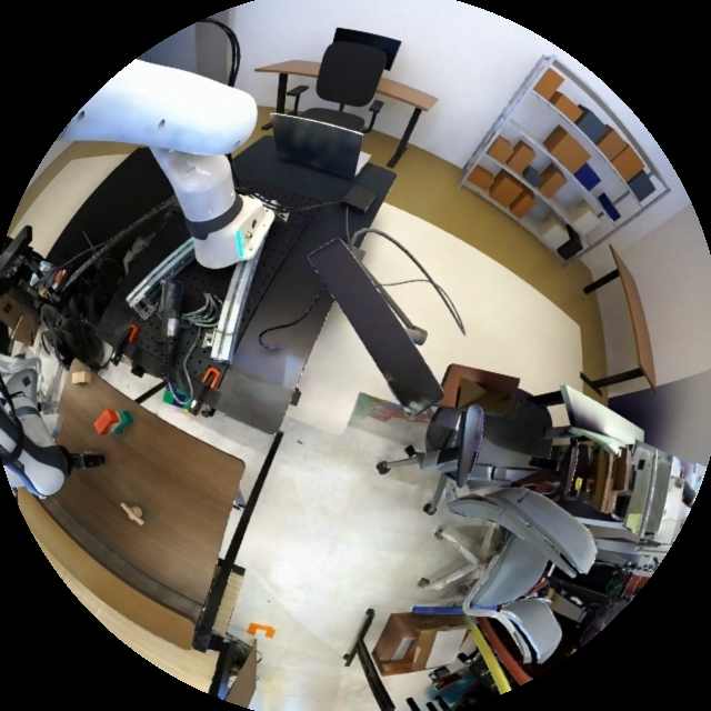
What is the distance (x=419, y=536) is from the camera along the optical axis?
1148 millimetres

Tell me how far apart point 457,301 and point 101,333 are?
1.831 metres

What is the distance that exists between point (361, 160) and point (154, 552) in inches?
55.47

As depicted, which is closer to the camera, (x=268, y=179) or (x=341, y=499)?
(x=268, y=179)

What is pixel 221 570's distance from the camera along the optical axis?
448 mm

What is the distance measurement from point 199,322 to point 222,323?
0.086m

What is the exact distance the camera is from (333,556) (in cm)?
103.2

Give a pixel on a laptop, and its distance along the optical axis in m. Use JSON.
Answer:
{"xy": [333, 144], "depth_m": 0.600}

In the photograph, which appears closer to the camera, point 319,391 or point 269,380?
point 269,380

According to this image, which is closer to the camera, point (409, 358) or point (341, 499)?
point (409, 358)

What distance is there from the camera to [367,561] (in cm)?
105.4

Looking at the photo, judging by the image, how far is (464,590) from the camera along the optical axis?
1.041 m

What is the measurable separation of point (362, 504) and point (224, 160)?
4.611 ft

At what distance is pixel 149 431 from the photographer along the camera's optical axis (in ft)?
1.455

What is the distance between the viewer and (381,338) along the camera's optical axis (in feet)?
0.669

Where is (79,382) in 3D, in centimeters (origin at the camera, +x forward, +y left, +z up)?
(38.5, 73.4, -7.2)

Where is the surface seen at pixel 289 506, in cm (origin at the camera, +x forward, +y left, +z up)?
(106.8, 32.4, -73.7)

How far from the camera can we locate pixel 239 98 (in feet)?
0.547
